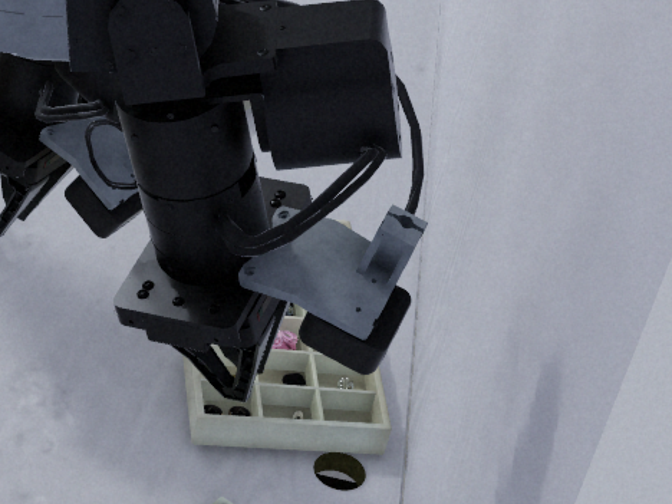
Question: Let me know how far beyond the point at <240, 165> the point at <356, 435> sits along the viewing direction. Measure in m. Leave out the unit.
Answer: 0.44

Question: Find the depth of the point at <137, 59>. Measure in m. Leave out the unit.
Answer: 0.88

Question: How far is the point at <295, 118> from where the picture was taken? Measure in m. Leave out the unit.
Answer: 0.92

